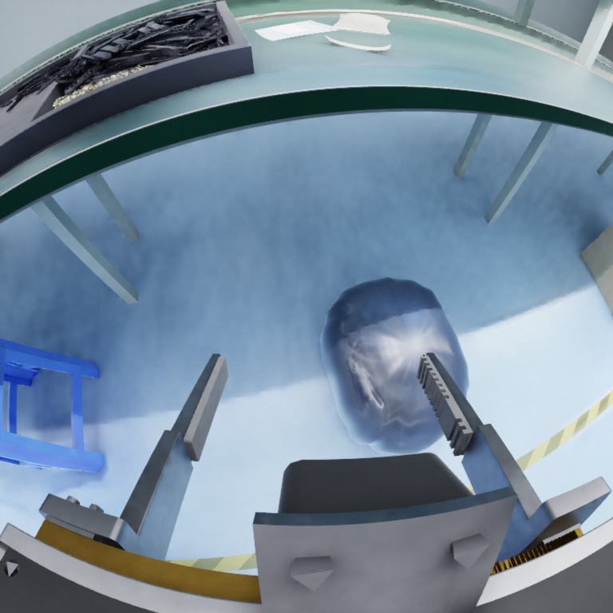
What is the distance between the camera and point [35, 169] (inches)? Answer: 7.8 in
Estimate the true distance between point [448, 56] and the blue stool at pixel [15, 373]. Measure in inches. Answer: 56.4 in
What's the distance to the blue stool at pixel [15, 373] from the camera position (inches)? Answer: 30.1 in
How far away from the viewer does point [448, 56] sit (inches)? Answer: 11.2 in
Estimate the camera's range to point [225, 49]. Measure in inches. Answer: 8.2 in
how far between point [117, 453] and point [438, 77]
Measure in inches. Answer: 45.0 in
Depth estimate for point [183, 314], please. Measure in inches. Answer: 38.3 in
